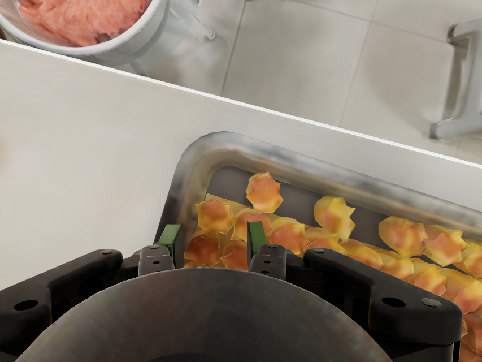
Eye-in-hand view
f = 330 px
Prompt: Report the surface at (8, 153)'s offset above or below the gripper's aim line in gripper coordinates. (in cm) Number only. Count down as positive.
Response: -4.9

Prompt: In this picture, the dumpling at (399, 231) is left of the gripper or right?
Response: right

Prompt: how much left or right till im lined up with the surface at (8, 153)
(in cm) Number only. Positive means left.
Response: +18.6

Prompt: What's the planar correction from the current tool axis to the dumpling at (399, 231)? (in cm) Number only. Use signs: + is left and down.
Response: (-14.9, +1.3)

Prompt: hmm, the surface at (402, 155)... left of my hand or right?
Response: right

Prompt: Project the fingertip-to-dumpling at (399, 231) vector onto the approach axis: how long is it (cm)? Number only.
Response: 8.1

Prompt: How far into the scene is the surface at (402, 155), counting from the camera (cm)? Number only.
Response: 29.3

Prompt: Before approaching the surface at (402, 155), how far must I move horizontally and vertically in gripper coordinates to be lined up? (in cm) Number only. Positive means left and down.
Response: (-16.5, -4.7)

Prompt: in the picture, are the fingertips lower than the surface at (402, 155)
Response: yes

